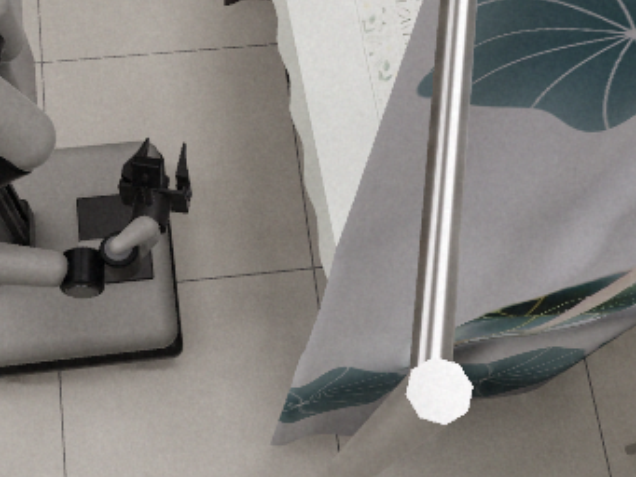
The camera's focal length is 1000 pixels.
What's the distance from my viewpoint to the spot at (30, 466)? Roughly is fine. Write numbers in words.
two hundred fourteen centimetres
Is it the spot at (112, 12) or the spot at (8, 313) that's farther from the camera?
the spot at (112, 12)
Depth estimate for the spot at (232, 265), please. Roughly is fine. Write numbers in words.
two hundred thirty-three centimetres
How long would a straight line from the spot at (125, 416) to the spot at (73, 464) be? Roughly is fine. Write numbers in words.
fifteen centimetres
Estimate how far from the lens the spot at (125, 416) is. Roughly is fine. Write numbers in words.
two hundred nineteen centimetres
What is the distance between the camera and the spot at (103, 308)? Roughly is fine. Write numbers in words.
two hundred seven centimetres
